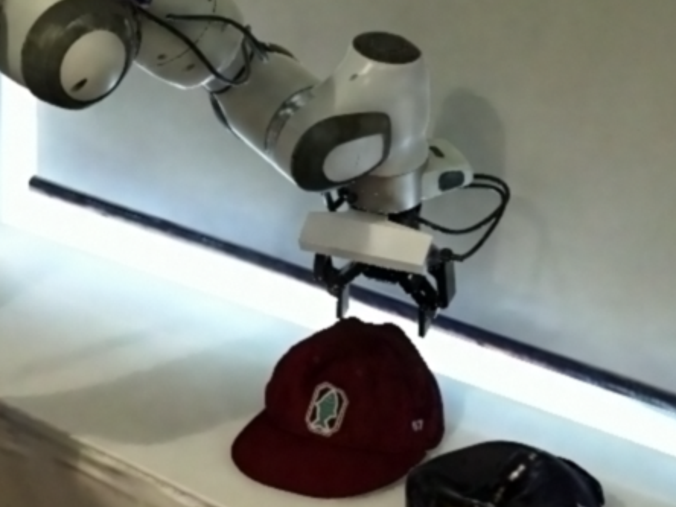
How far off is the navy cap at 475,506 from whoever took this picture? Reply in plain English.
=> The depth of the navy cap at 475,506 is 10.4 feet.
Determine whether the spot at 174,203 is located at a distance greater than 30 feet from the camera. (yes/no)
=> No
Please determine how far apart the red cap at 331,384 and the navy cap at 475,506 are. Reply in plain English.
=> The Euclidean distance from the red cap at 331,384 to the navy cap at 475,506 measures 0.8 feet.
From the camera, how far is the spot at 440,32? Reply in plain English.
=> The camera depth at the spot at 440,32 is 11.3 feet.
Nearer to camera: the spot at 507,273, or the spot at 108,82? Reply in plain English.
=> Of the spot at 507,273 and the spot at 108,82, nearest the camera position is the spot at 108,82.
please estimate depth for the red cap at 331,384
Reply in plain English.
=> Along the camera's viewing axis, the red cap at 331,384 is 11.1 feet out.
